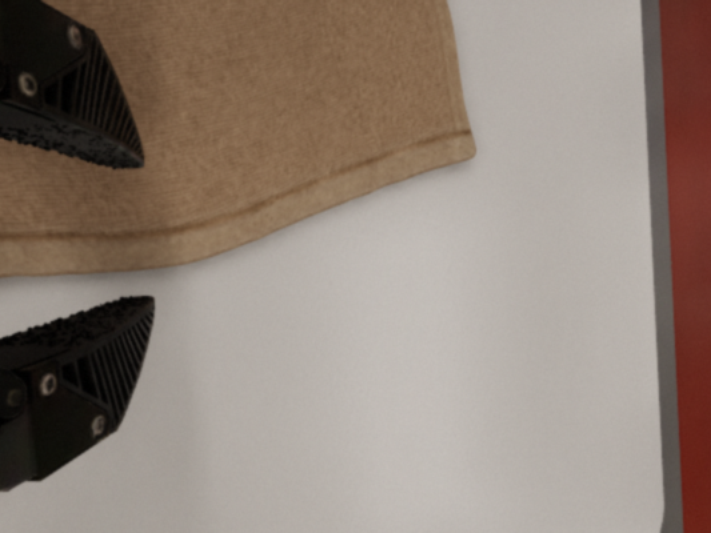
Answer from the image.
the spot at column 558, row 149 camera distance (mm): 377
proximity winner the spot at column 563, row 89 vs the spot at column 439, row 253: spot at column 439, row 253
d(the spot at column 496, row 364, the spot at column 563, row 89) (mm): 185
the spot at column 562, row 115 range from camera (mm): 377
